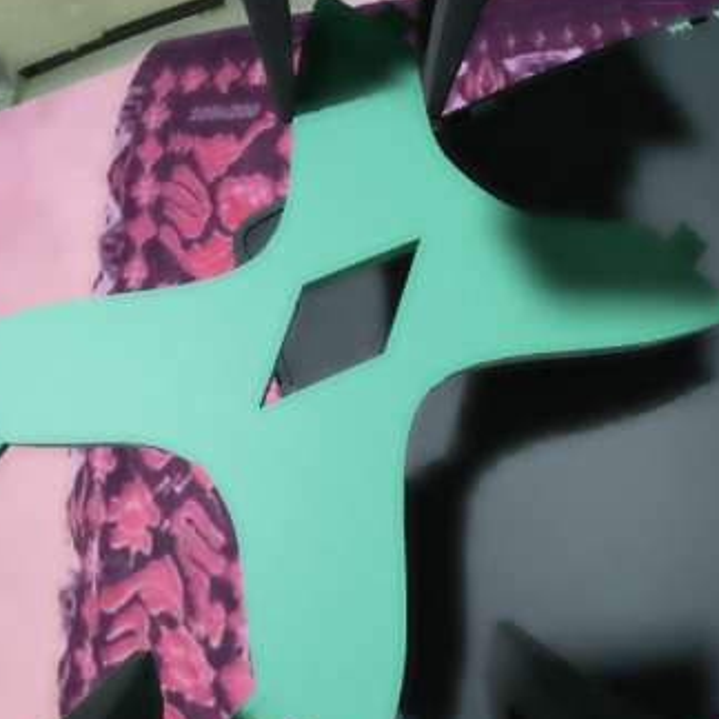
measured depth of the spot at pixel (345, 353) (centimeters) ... 21.1
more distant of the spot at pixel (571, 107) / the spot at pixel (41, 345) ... spot at pixel (571, 107)
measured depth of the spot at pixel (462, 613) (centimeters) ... 17.8
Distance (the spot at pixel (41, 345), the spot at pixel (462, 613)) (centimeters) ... 12.9
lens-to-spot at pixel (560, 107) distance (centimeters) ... 20.9
